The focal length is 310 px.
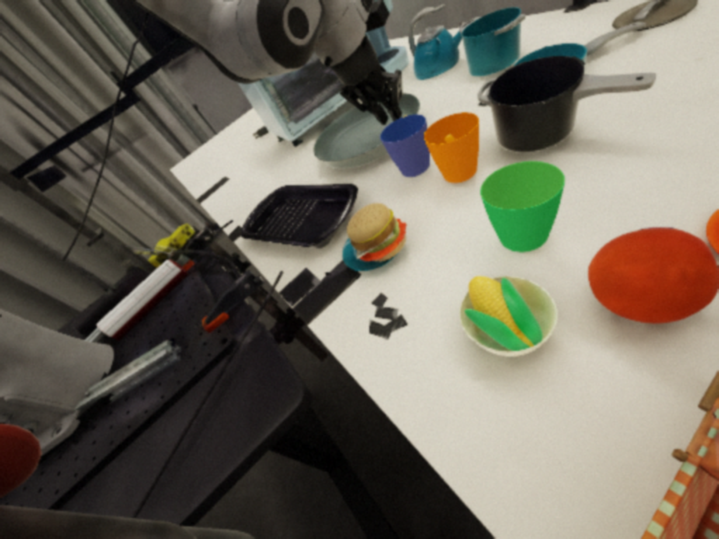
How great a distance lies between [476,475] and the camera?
0.835 feet

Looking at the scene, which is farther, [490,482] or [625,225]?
[625,225]

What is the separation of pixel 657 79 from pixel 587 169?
0.685 feet

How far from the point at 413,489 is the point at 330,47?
110.4cm

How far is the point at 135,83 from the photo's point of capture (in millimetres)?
766

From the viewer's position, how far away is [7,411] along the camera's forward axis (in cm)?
39.1

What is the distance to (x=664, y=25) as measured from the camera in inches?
20.90

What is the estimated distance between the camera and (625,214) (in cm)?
34.5

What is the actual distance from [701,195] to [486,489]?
0.362m

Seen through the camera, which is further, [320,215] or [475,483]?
[320,215]

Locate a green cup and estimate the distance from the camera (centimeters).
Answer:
(507,207), 38.3 centimeters

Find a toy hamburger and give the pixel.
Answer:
(372, 221)

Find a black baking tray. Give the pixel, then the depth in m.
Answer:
(287, 223), 0.623 m

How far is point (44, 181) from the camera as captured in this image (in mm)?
912

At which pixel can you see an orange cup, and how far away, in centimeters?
(459,167), 46.3 centimeters

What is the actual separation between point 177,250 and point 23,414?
1.255 ft

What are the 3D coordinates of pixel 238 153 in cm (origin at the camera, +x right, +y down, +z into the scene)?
(-40.8, -38.9, 105.7)

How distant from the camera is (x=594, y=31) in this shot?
612 millimetres

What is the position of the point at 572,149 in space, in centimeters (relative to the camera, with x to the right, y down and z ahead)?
(29.7, -16.7, 43.9)

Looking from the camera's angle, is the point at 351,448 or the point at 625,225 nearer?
the point at 625,225

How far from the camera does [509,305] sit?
27.9 cm

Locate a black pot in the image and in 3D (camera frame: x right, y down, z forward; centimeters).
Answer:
(534, 93), at (27.3, -27.5, 49.1)
